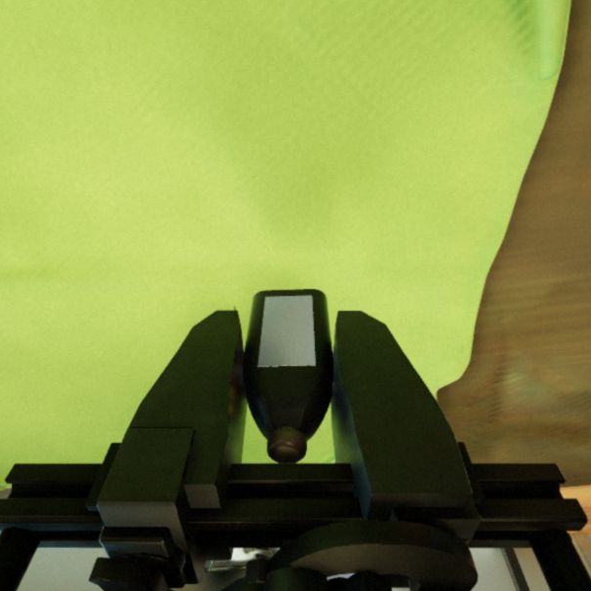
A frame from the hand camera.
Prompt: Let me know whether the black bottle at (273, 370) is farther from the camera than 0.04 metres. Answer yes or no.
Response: yes

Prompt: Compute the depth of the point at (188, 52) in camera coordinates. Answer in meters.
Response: 0.103 metres

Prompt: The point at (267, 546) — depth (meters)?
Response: 0.070 metres

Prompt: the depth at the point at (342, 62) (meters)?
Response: 0.104 metres

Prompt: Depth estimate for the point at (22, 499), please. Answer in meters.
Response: 0.068 metres

